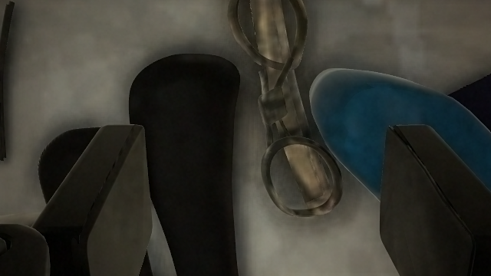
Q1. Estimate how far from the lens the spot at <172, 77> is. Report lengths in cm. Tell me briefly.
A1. Close to 18.0 cm.

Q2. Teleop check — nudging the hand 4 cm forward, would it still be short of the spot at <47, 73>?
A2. Yes.

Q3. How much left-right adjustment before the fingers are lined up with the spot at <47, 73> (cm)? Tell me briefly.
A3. For the spot at <47, 73>: 6.8 cm to the left.

